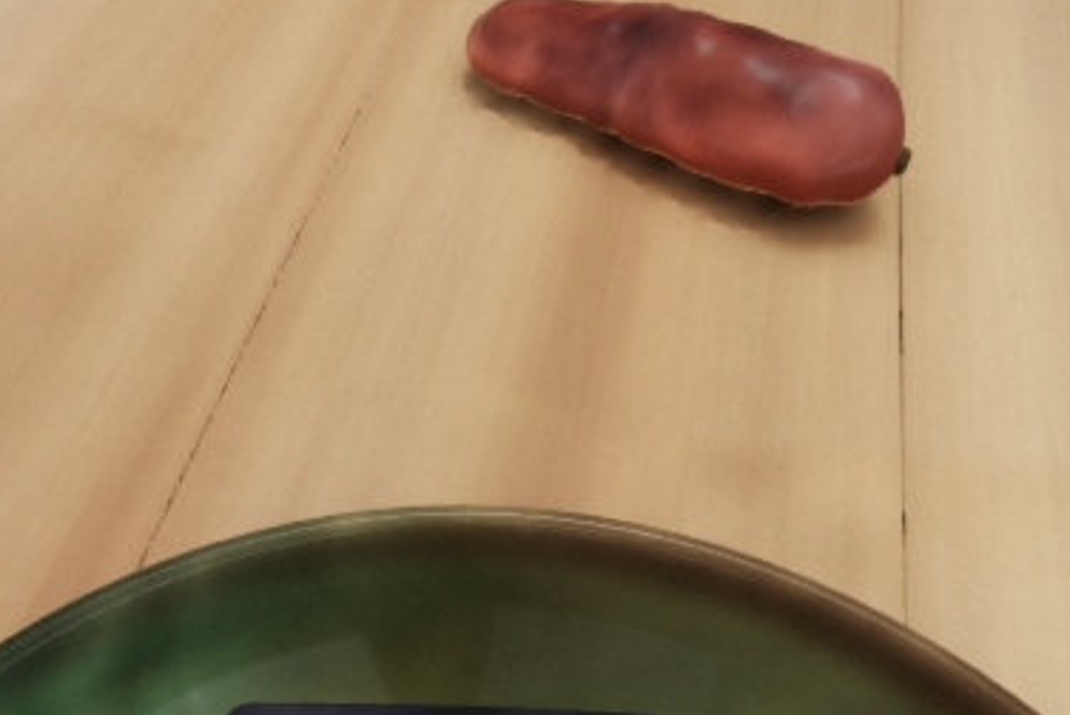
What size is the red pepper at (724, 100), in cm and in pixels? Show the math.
True size ≈ 12.9 cm
Opposite edges: (476, 20), (910, 160)
Size in the image = √((910 − 476)² + (160 − 20)²) = 456 px
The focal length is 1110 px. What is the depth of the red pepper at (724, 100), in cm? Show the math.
Depth = focal length × true size / size in the image = 1110 × 12.9 / 456 = 31.4 cm
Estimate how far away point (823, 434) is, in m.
0.259
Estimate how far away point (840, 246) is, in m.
0.298
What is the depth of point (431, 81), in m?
0.345
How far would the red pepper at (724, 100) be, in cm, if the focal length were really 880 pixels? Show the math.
Depth = focal length × true size / size in the image = 880 × 12.9 / 456 = 24.9 cm
